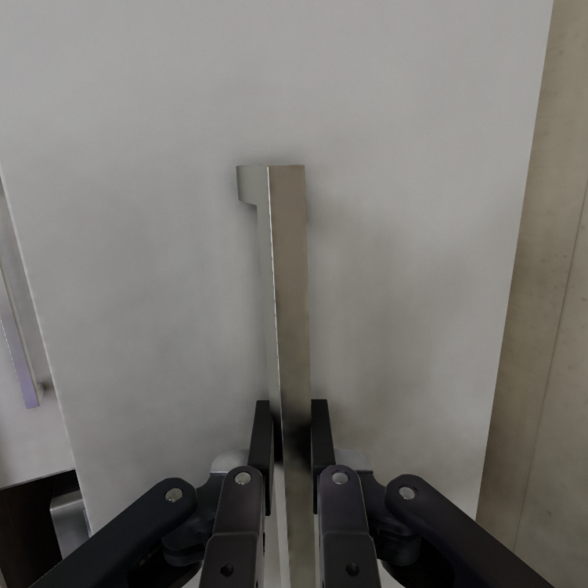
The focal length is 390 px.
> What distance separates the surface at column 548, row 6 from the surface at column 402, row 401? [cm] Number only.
19.1
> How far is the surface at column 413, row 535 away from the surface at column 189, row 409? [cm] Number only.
9.0
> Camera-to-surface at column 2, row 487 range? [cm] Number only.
47.5
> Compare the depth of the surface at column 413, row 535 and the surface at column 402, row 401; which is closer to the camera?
surface at column 413, row 535
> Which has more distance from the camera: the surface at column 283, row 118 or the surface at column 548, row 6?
surface at column 548, row 6
